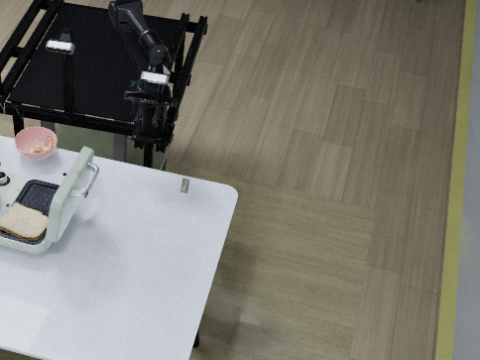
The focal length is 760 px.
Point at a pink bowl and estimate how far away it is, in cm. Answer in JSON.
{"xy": [24, 146], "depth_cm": 240.4}
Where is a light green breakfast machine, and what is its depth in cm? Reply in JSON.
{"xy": [57, 201], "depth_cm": 192.9}
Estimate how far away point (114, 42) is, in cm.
290.5
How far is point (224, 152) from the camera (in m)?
3.62
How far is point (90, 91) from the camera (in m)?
2.69
